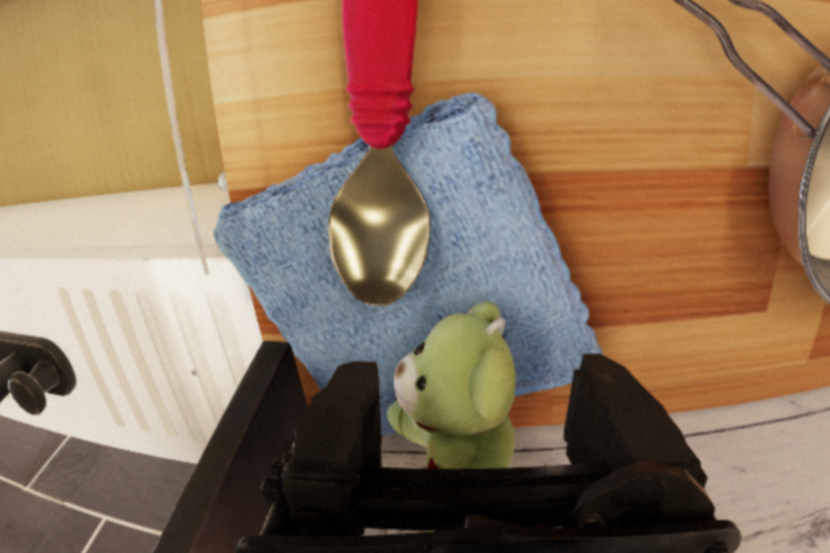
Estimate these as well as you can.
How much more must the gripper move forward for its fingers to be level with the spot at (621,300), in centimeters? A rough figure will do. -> 4
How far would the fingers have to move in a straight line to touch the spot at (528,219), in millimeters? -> 56
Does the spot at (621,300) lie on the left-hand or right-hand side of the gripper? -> right
